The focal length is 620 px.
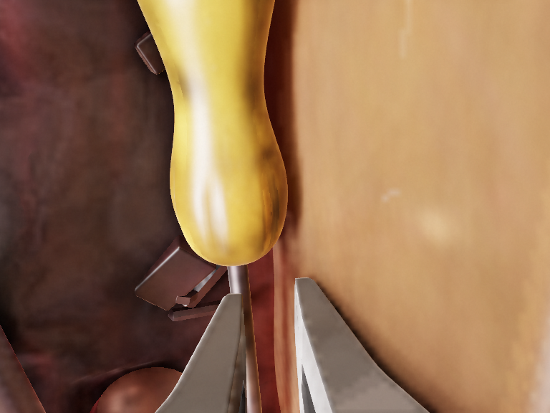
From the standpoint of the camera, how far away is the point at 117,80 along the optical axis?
0.327ft

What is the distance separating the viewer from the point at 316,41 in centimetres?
8.7

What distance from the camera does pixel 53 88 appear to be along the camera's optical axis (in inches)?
3.65

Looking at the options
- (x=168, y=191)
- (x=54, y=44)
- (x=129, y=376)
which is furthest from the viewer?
(x=129, y=376)

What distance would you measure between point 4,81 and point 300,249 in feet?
0.188

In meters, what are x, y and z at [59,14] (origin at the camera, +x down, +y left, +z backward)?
(-0.027, 0.030, -0.086)

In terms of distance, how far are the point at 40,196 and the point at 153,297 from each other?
34 millimetres

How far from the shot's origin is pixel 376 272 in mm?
84

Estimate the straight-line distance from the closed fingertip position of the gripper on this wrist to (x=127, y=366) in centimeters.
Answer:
3.8

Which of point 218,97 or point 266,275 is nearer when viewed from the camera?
point 218,97

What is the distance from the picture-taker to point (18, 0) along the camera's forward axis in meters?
0.081

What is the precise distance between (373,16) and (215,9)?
2.2 cm

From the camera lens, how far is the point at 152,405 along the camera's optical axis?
0.408ft

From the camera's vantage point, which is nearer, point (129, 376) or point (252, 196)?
point (252, 196)

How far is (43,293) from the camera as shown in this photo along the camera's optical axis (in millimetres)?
103

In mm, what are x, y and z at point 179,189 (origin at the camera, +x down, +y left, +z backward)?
(-3, 15, -99)

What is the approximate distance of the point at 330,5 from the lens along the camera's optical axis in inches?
3.16

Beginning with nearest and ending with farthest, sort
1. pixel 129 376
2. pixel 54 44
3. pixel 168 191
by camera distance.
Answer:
pixel 54 44 → pixel 168 191 → pixel 129 376

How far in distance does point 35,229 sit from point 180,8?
4.4cm

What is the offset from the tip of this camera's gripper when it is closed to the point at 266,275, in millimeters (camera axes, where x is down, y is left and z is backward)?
(-4, 1, -21)

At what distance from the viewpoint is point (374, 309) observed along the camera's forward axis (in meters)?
0.087

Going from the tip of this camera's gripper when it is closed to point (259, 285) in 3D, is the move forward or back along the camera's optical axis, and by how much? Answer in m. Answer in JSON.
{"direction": "forward", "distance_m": 0.021}

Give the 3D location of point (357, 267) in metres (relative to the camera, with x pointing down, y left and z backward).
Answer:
(0.009, -0.012, -0.090)

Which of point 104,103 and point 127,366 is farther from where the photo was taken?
point 127,366

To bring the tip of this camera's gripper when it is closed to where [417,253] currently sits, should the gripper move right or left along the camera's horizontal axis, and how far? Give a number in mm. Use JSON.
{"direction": "right", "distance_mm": 17}

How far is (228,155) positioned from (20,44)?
0.033m

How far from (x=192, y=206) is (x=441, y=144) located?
1.85 inches
